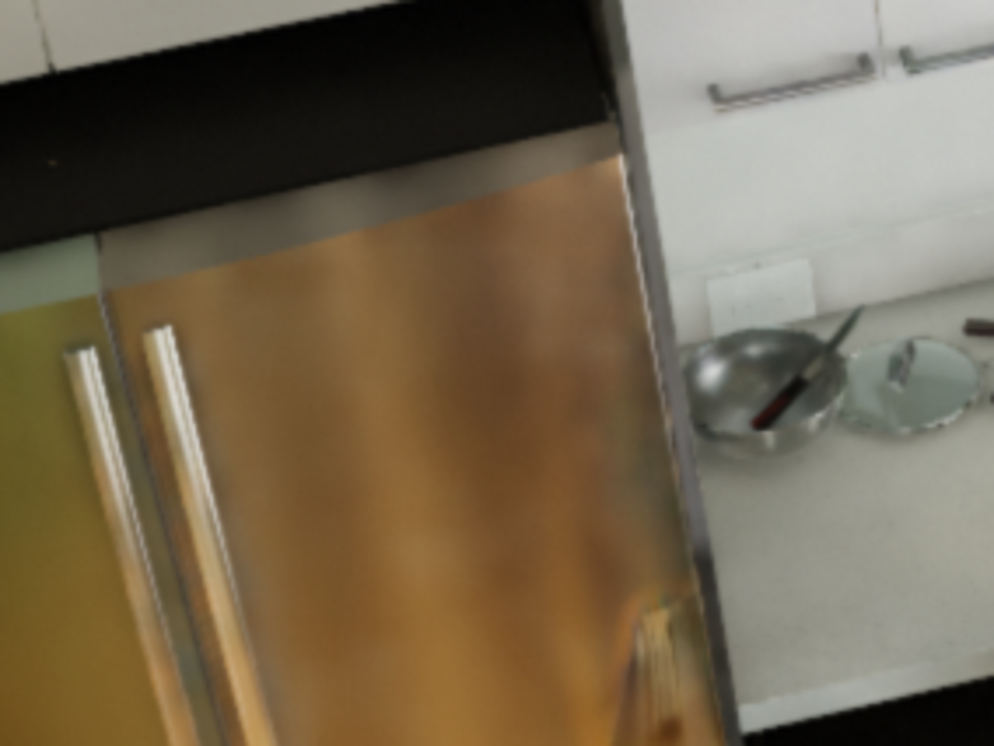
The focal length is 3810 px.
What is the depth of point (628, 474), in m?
3.473
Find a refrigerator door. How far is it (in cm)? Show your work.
Location: (393, 558)
Opposite edges: (196, 613), (684, 507)
Apparent span = sqrt((684 - 196)^2 + (613 - 507)^2) = 499 px
Actual span: about 45.9 cm
Depth = focal length * actual span / apparent span = 3810 * 45.9 / 499 = 350.5 cm
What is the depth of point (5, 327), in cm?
320.7
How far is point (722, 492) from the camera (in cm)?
423.1
